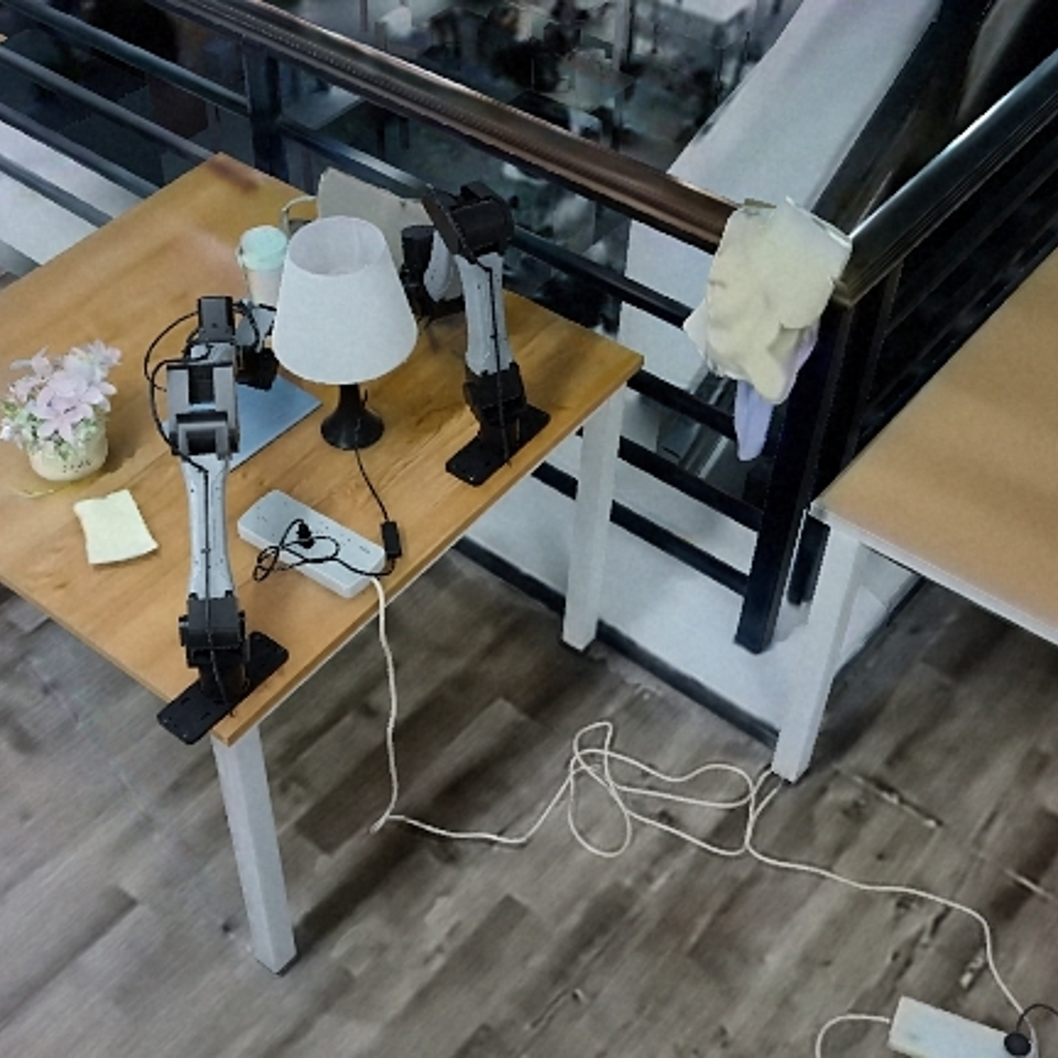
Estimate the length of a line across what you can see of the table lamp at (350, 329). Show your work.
Real size ≈ 21.0 cm
Edge pixels: (277, 356), (408, 308)
Size in the image = sqrt((408 - 277)^2 + (356 - 308)^2) = 140 px
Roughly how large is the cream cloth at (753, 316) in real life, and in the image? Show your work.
Real size ≈ 30.1 cm
Edge pixels: (727, 376), (802, 206)
Size in the image = sqrt((802 - 727)^2 + (376 - 206)^2) = 186 px
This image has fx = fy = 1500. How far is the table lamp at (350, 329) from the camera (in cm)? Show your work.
Distance = focal length * real size / size in the image = 1500 * 21.0 / 140 = 225.0 cm
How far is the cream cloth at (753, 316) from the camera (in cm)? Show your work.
Distance = focal length * real size / size in the image = 1500 * 30.1 / 186 = 242.7 cm
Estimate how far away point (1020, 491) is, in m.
2.350
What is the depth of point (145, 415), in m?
2.479
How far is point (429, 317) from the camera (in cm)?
239.6
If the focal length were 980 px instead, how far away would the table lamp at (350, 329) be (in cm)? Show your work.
Distance = focal length * real size / size in the image = 980 * 21.0 / 140 = 147.0 cm
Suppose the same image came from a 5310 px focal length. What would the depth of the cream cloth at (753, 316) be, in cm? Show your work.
Distance = focal length * real size / size in the image = 5310 * 30.1 / 186 = 859.3 cm
